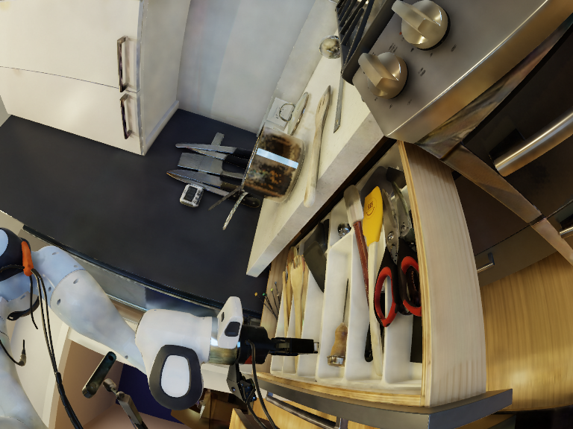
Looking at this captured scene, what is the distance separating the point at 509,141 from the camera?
8.52 inches

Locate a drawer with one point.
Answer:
[437, 240]

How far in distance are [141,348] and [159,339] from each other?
41 mm

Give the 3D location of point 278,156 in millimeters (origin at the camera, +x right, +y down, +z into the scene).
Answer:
(-16, -117, 517)

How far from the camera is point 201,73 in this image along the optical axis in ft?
3.032

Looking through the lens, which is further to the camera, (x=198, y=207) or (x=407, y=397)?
(x=198, y=207)

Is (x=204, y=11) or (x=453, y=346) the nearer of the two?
(x=453, y=346)

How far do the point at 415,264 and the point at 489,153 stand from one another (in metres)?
0.167

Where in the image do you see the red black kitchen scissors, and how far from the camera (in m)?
(400,272), 0.309 m

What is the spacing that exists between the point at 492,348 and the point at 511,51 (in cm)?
104.5

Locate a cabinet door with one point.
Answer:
(92, 100)

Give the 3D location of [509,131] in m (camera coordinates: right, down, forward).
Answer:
(0.257, -0.096, 0.216)

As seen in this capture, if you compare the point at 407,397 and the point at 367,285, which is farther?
the point at 367,285

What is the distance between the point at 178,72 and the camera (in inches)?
36.29

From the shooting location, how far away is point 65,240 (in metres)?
0.637

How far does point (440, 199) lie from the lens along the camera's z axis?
29.4 centimetres

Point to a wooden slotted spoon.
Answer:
(319, 116)

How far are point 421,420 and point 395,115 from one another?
0.886ft

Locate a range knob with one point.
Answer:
[394, 68]

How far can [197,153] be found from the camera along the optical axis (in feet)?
3.261

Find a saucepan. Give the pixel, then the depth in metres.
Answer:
(272, 165), 0.517 metres

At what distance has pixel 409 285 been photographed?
30.6cm

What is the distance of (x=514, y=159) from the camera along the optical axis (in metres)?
0.205
